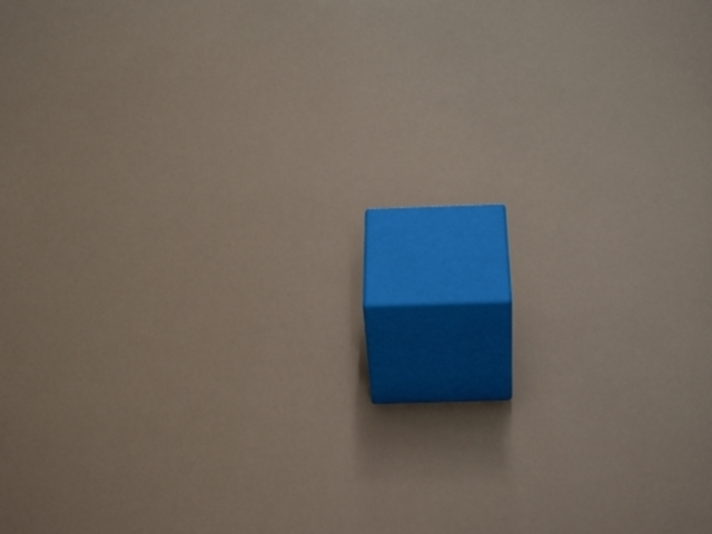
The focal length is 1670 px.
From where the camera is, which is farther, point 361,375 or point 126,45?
point 126,45

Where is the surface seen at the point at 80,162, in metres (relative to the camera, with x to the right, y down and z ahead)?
(-0.117, -0.044, 0.706)

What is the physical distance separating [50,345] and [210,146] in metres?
0.126

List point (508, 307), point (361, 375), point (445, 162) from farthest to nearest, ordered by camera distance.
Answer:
point (445, 162)
point (361, 375)
point (508, 307)

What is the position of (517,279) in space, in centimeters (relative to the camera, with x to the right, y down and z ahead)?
(6.2, 0.5, 63.8)

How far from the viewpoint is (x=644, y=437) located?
0.577m

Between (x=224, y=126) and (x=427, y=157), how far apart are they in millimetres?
91

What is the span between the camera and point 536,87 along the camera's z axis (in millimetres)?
724

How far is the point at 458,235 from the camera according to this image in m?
0.583

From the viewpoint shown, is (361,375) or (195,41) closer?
(361,375)

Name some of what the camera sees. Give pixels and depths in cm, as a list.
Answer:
- blue block (446,336): 57.0 cm

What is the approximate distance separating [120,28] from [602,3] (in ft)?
0.732

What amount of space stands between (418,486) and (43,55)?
309 mm

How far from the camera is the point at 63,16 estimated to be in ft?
2.581

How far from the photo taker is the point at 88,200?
2.257ft

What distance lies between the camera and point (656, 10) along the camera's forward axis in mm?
759

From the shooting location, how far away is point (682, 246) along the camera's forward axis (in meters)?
0.645

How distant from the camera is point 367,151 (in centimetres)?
69.9
